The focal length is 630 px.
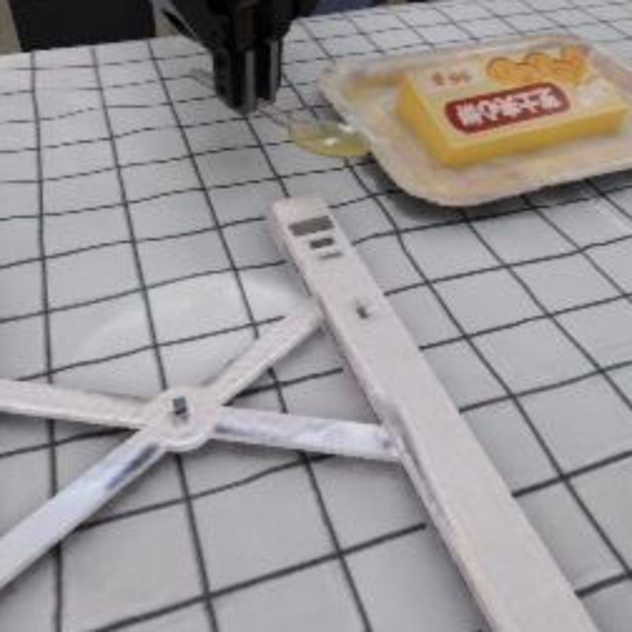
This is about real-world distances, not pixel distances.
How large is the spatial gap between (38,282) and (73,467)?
4.39 inches

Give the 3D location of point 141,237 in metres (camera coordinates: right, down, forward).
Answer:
(-0.098, -0.045, 0.345)

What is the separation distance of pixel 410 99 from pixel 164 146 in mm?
172

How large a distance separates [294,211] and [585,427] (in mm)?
172

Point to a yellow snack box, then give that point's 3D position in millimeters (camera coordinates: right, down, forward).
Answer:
(540, 91), at (157, -158, 427)

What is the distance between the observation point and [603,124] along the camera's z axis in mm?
430

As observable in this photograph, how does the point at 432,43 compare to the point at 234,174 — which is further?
the point at 432,43

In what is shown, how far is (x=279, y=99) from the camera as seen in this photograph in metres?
0.458

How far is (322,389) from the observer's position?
28.4 cm

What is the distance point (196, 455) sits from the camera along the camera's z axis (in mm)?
260

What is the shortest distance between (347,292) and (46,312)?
0.147 m

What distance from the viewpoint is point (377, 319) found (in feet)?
0.946

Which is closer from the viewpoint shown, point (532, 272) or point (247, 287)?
point (247, 287)

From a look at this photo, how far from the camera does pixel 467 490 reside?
0.238 metres

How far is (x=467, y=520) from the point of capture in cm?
23.0

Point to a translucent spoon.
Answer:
(342, 146)

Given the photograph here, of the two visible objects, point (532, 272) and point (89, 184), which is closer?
point (532, 272)

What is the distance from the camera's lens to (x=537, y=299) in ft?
1.078

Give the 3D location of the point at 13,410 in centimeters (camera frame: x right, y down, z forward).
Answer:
(-12.2, 3.6, 25.6)
